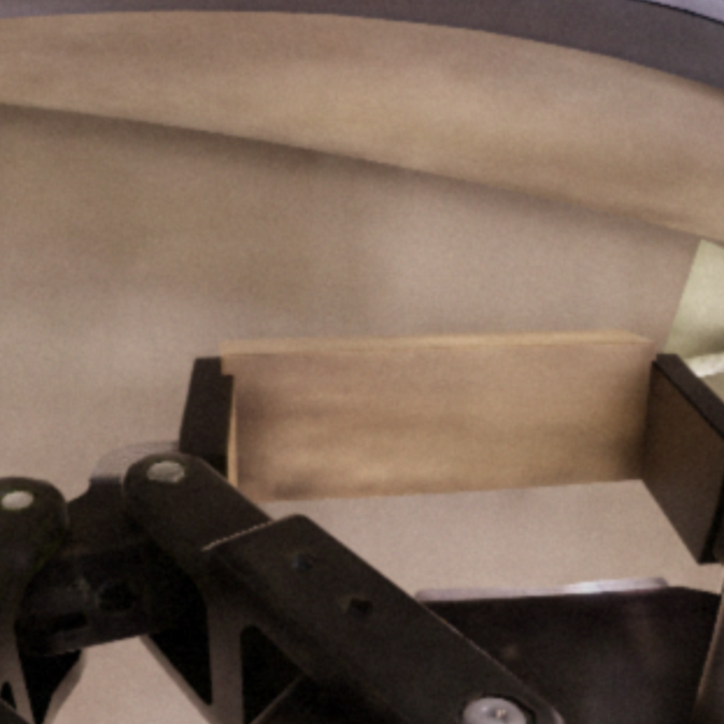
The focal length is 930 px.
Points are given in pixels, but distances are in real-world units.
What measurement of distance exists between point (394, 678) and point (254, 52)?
89mm

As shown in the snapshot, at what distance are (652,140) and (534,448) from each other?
0.056m

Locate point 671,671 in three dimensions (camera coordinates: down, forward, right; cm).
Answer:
(3.0, 8.5, 3.1)

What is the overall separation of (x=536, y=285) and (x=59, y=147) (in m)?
0.115

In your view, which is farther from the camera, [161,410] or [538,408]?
[161,410]

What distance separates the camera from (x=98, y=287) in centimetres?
20.3

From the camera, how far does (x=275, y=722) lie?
0.254ft

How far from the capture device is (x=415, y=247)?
21.3 cm

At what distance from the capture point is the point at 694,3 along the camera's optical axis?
0.095 metres

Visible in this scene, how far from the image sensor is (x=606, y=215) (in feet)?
0.716

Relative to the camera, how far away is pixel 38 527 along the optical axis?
100 mm

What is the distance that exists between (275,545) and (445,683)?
25mm

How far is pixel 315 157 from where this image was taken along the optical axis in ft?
0.673

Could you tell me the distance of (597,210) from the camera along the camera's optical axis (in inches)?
8.57

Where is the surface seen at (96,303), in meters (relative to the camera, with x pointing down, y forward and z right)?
(-0.013, 0.204, -0.060)
